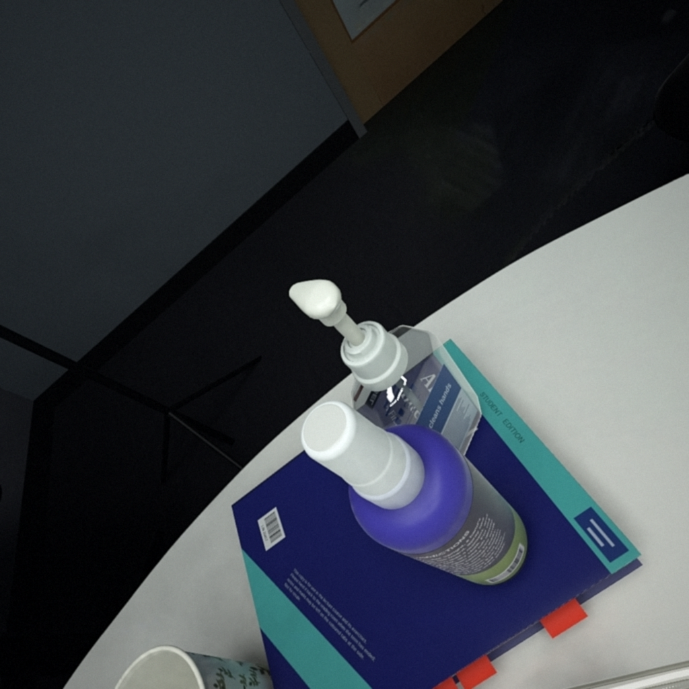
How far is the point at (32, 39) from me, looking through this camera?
1.43 m.

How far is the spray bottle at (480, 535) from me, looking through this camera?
0.18 m.

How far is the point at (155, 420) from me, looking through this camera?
1.79 m.

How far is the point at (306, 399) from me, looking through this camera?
1.43 m.

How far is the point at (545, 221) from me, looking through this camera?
1.30 m.

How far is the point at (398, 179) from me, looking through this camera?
1.76 m.

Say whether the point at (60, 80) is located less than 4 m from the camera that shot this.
Yes.

